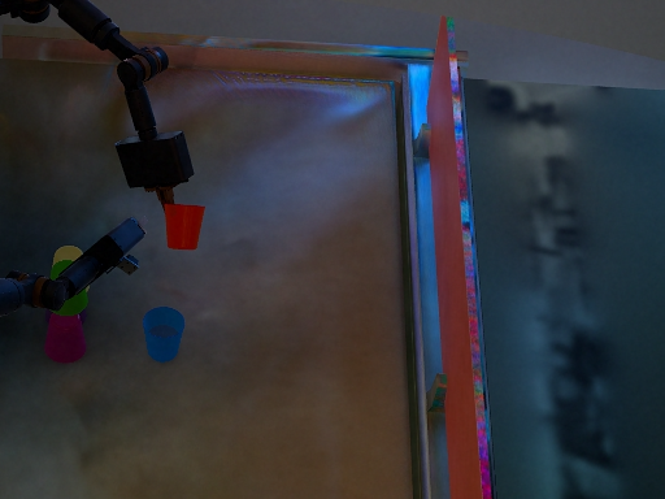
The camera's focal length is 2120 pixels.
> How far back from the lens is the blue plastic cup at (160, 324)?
Close to 402cm.
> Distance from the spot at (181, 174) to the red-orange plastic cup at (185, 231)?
Just about 11cm.
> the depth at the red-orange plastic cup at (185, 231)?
I'd say 404cm.
